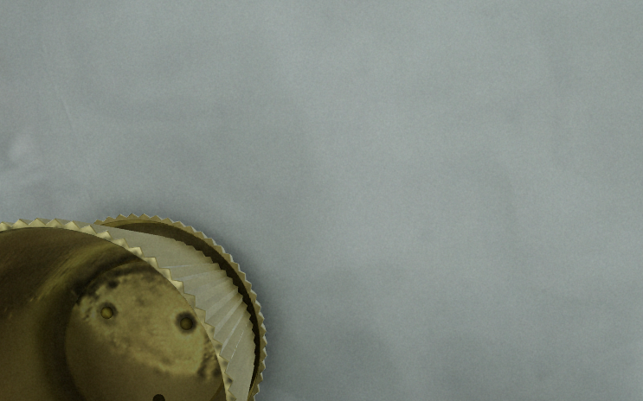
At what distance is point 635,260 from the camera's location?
0.275 m

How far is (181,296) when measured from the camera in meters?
0.277

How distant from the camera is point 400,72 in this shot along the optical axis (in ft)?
0.920

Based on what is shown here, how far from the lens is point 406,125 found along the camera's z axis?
280 mm

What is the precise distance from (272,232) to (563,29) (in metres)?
0.127

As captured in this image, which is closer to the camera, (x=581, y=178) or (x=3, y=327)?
(x=3, y=327)

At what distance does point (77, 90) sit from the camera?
11.38 inches

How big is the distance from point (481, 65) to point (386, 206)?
0.061 m

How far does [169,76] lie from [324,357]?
0.118m

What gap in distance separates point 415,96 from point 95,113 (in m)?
0.118

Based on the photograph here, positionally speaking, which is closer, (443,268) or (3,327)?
(3,327)

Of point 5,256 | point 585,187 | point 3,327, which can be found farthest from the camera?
point 585,187

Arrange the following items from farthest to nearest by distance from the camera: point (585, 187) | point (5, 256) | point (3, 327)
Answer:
point (585, 187)
point (3, 327)
point (5, 256)

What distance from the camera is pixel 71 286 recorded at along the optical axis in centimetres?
28.2

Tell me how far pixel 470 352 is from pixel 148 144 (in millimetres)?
139

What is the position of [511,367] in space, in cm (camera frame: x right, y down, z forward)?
(6.8, 6.0, 27.9)

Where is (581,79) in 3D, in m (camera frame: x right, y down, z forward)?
(0.092, -0.043, 0.276)

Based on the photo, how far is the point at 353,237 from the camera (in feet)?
0.926

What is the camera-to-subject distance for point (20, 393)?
0.261 metres

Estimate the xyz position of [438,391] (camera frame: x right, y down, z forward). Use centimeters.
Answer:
(4.2, 6.9, 28.1)

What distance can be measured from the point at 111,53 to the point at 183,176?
5.3cm

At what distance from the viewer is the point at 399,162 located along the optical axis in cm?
28.1

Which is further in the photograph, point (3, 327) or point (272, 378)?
point (272, 378)
